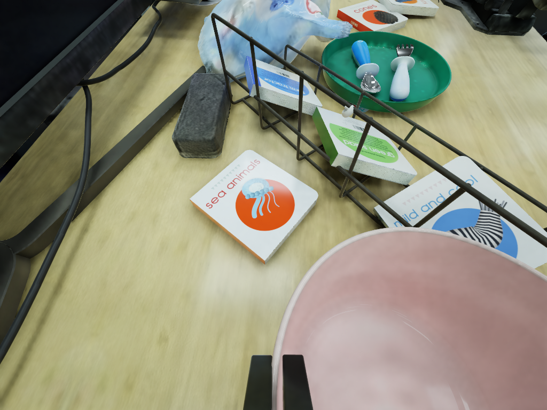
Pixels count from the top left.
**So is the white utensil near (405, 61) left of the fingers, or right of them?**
In the photo, the white utensil near (405, 61) is found to the right of the gripper.

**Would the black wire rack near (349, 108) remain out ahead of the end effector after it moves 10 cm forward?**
No

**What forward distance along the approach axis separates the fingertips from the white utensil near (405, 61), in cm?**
Moving straight along its axis, the tool tip reaches the level of the white utensil near (405, 61) after 23.9 cm.

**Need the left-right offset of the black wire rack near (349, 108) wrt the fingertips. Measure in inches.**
In the left-right direction, the black wire rack near (349, 108) is displaced from the claw by 1.9 in right.

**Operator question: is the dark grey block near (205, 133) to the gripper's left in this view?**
Yes

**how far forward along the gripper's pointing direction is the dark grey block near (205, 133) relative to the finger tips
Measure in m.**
Projected onto the approach axis, the distance from the fingertips to the dark grey block near (205, 133) comes to 0.165 m.

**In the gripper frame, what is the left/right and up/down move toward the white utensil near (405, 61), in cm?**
The sideways and vertical offset from the gripper's axis to the white utensil near (405, 61) is 19.3 cm right and 28.7 cm up.

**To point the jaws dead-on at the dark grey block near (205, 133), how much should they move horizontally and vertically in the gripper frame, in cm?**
In the gripper's own frame, pointing the fingers straight at the dark grey block near (205, 133) calls for a shift of 7.6 cm left and 15.1 cm up.

